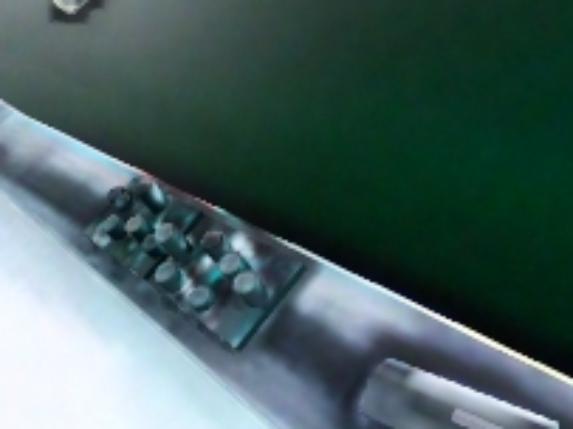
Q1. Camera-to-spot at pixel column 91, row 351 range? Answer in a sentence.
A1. From the viewpoint of this photo, the spot at pixel column 91, row 351 is 102 millimeters away.

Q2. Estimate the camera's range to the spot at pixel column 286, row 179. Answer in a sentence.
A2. In camera coordinates, the spot at pixel column 286, row 179 has a depth of 217 millimeters.

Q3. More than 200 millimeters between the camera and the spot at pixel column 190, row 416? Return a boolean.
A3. false

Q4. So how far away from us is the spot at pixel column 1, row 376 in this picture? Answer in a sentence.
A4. Along the camera's viewing axis, the spot at pixel column 1, row 376 is 109 millimeters out.

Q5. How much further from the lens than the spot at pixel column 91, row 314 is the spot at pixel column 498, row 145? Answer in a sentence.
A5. From the camera, the spot at pixel column 498, row 145 is more distant than the spot at pixel column 91, row 314 by 71 millimeters.

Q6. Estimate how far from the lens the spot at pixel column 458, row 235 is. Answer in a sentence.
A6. The spot at pixel column 458, row 235 is at a depth of 164 millimeters.

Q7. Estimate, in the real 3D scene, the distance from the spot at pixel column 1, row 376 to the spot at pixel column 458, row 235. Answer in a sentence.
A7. The Euclidean distance from the spot at pixel column 1, row 376 to the spot at pixel column 458, row 235 measures 127 millimeters.

